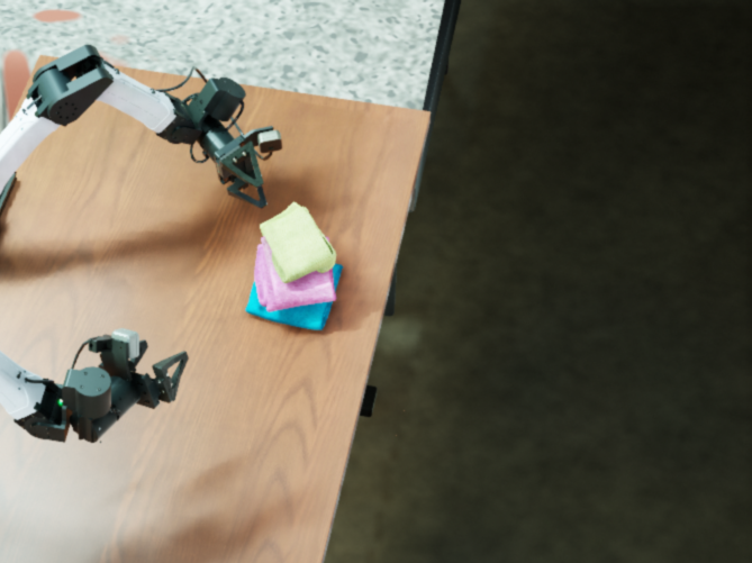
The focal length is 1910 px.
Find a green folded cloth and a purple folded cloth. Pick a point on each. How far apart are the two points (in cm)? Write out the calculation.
Green folded cloth: pixel (296, 246), depth ~ 337.7 cm
Purple folded cloth: pixel (292, 294), depth ~ 335.2 cm
Gap across the image ~ 8.6 cm
Depth gap = 337.7 - 335.2 = 2.5 cm
Straight-line distance = sqrt(gap across the image**2 + depth gap**2) = sqrt(8.6**2 + 2.5**2) = 9.0 cm
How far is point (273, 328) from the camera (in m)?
3.40
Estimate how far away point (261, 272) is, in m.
3.44
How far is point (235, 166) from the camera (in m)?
3.42
